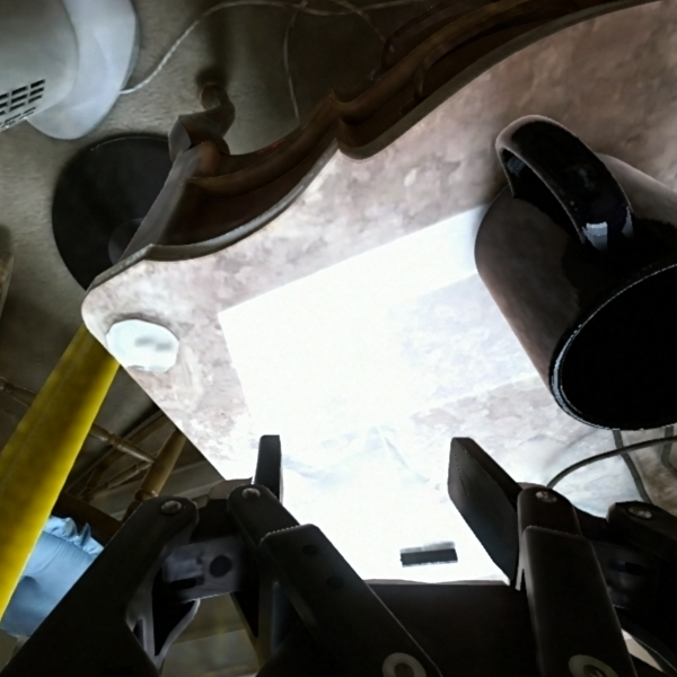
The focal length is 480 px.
Euclidean distance to the black mug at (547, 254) from fingertips: 10.6 centimetres
TCP-closest the point at (537, 465) or the small battery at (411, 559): the point at (537, 465)
the point at (657, 69) alignment move from the gripper axis: 13.0 centimetres to the right / 14.6 centimetres up
